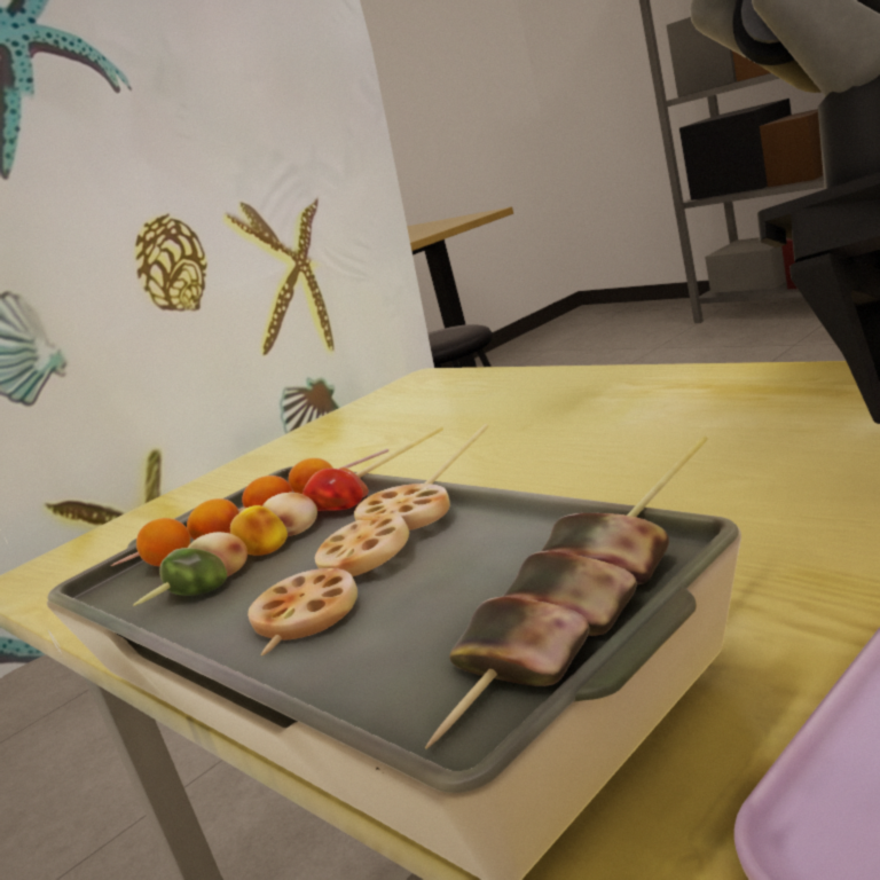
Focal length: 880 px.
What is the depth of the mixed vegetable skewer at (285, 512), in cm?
56.0
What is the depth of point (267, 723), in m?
0.367
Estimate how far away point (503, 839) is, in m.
0.298
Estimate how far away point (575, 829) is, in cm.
35.2
